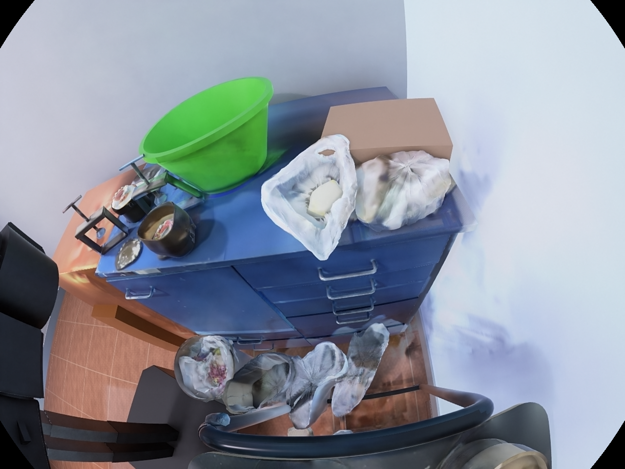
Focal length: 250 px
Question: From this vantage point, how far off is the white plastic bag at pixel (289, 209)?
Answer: about 36.1 cm

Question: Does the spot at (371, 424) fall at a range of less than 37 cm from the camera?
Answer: no

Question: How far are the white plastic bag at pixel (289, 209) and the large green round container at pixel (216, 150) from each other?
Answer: about 18.3 cm

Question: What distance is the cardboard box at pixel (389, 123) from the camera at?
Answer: about 45.6 cm

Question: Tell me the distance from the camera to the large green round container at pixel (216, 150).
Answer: about 40.6 cm

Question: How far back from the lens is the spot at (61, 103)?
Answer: about 54.9 cm

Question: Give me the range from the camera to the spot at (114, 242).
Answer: about 51.3 cm

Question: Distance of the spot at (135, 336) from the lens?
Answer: about 97.6 cm

